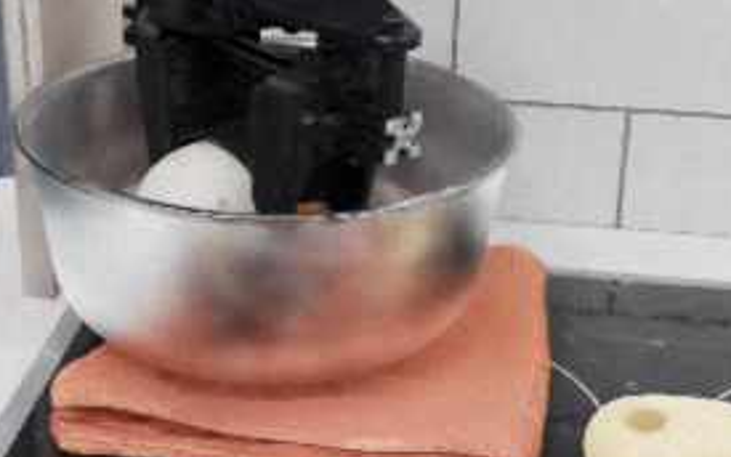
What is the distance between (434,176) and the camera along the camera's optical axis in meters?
0.443

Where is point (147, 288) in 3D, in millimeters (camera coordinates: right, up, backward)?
(-47, -13, -367)

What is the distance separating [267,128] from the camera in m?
0.373

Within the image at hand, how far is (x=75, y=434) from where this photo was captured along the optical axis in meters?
0.369

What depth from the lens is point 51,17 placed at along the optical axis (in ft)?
1.376

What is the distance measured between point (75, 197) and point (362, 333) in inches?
2.72

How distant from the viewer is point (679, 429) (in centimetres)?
35.2

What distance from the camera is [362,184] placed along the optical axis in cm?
39.0

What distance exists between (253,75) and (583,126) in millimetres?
130

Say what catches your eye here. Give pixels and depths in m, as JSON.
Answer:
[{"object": "toy knife", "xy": [641, 439], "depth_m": 0.348}, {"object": "silver metal container", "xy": [227, 314], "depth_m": 0.364}]

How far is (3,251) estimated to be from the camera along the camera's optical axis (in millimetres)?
469

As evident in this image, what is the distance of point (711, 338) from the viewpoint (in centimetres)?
42.7

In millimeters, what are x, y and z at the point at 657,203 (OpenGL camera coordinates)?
(83, 7, -492)
